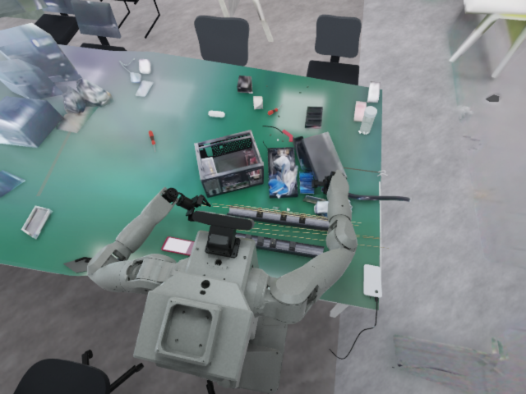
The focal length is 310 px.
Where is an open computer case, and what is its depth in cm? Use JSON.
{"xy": [215, 177], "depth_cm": 171.7}
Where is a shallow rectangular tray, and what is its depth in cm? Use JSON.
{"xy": [39, 220], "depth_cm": 179.0}
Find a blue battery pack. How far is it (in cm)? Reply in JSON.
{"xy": [307, 179], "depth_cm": 185.3}
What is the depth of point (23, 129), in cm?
193.6
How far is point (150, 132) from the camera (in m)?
2.065
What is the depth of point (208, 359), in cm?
69.8
